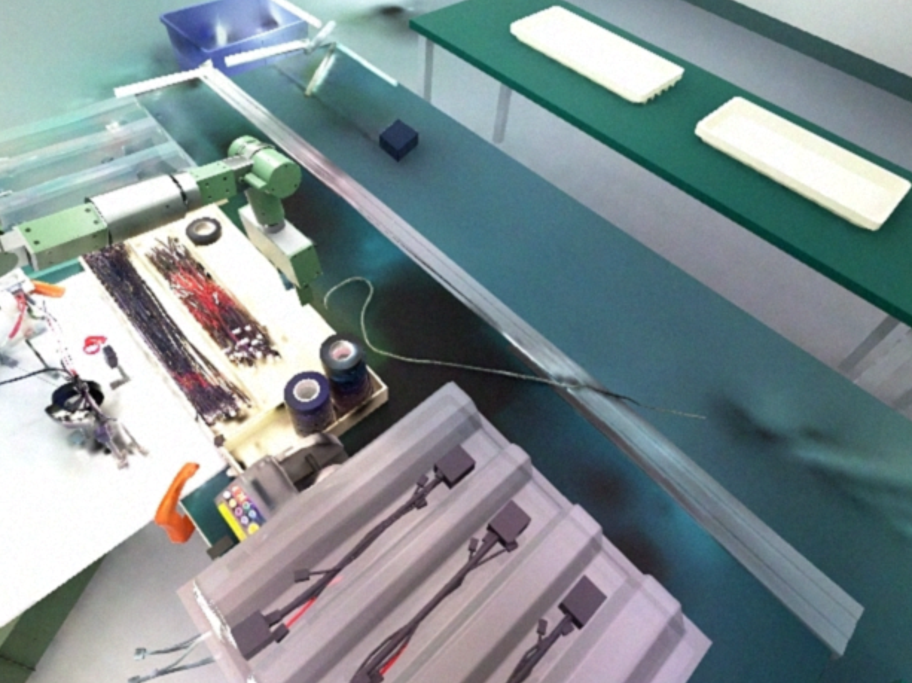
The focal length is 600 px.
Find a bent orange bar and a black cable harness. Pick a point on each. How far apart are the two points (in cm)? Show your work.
Bent orange bar: at (170, 517), depth ≈ 99.0 cm
Black cable harness: at (505, 526), depth ≈ 82.9 cm
Difference across the image ≈ 54.6 cm
Depth difference = 99.0 - 82.9 = 16.1 cm
Total distance = sqrt(difference across the image^2 + depth difference^2) = sqrt(54.6^2 + 16.1^2) = 56.9 cm
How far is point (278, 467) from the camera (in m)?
0.97
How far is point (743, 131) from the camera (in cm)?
198.8
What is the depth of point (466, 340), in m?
1.32
